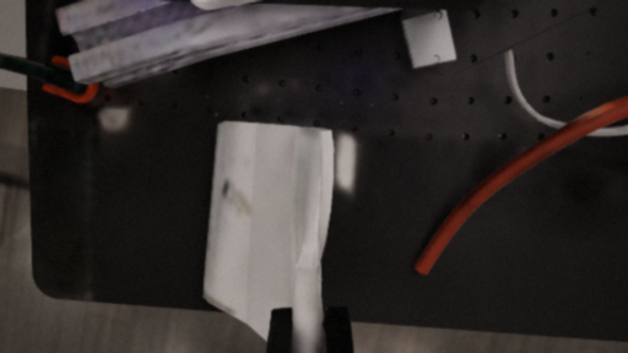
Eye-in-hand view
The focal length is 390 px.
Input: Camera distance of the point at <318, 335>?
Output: Approximately 4.8 inches.
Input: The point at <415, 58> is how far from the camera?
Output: Approximately 10.2 inches.
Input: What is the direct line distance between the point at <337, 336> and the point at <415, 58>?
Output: That's roughly 7.9 inches.
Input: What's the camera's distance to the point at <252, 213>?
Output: Around 10.6 inches.
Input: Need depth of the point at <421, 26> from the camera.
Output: Looks like 10.1 inches.
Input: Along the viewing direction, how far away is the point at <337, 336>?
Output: It's 4.6 inches away.
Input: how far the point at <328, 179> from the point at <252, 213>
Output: Around 5.7 inches.
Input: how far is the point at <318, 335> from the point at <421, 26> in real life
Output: Close to 8.4 inches.
